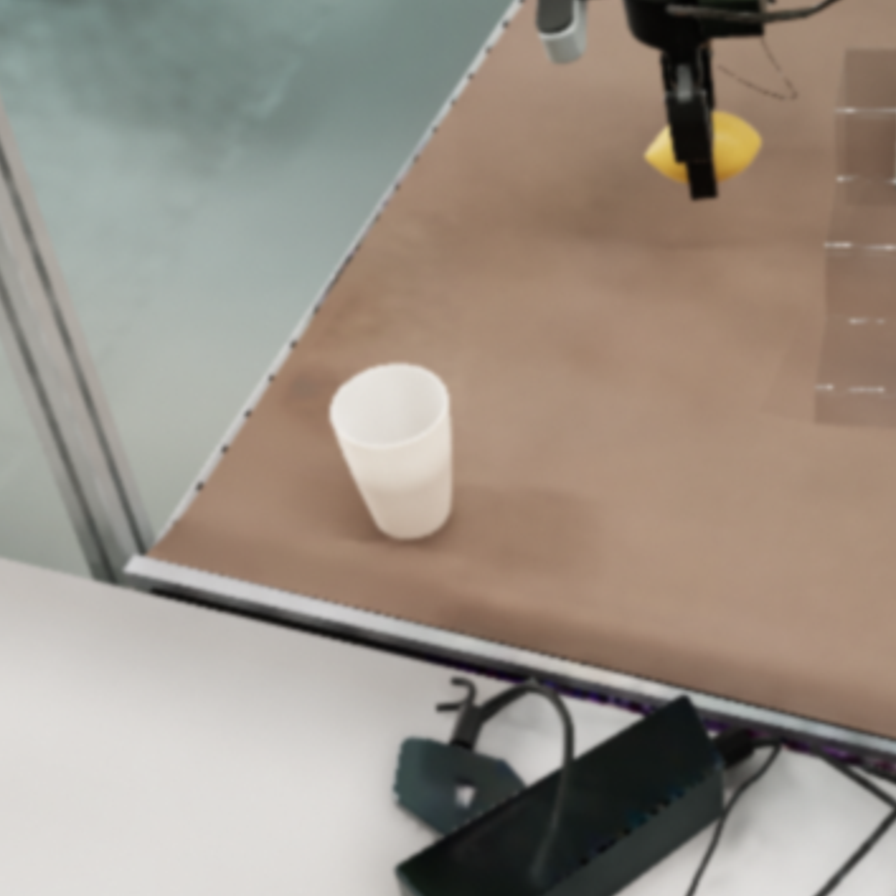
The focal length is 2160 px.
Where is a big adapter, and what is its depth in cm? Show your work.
Location: (455, 879)
Edges: (541, 777), (624, 889)
Size in pixels = sqrt((624 - 541)^2 + (889 - 777)^2) = 139 px
Actual size ≈ 8.3 cm
Depth = focal length * actual size / size in pixels = 2160 * 8.3 / 139 = 129.0 cm
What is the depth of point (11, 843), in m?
1.38
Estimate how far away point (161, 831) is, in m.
1.37
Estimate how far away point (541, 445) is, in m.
1.57
